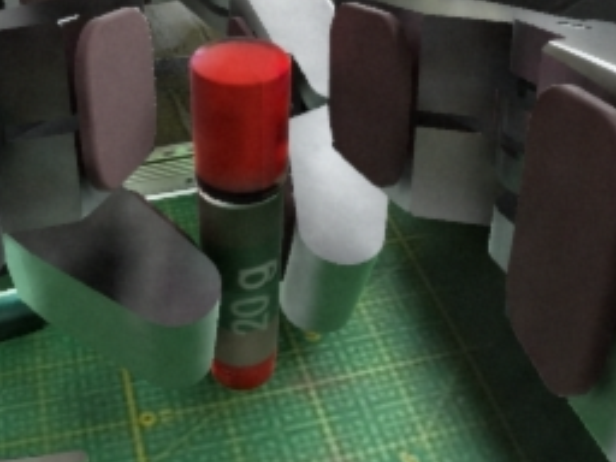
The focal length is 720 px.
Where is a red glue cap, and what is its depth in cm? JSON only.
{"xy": [227, 107], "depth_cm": 12.9}
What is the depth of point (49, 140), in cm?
10.7
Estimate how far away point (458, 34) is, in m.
0.10
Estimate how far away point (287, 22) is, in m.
0.20
